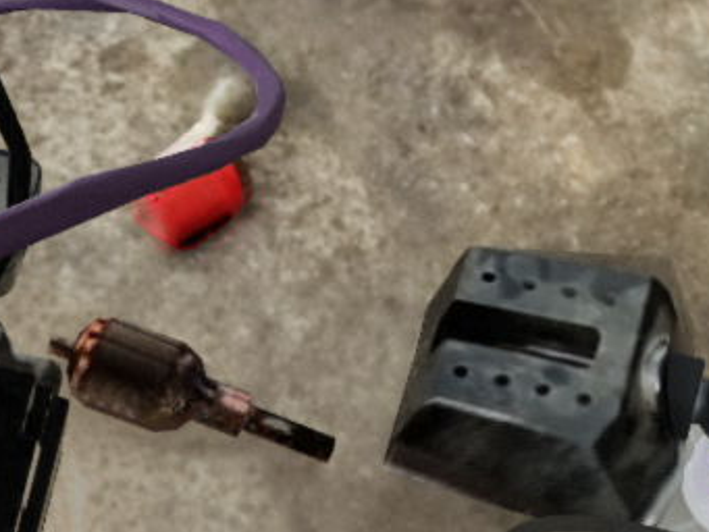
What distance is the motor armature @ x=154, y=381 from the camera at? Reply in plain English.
It's roughly 0.543 m from the lens.

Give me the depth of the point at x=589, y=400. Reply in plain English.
About 0.524 m.

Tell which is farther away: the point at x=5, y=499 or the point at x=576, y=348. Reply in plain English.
Probably the point at x=576, y=348.

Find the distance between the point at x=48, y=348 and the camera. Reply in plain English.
The point at x=48, y=348 sits about 0.554 m away.

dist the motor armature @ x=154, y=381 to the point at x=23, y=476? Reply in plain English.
I'd say 0.124 m.

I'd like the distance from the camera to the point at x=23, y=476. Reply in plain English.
0.422 m or so.

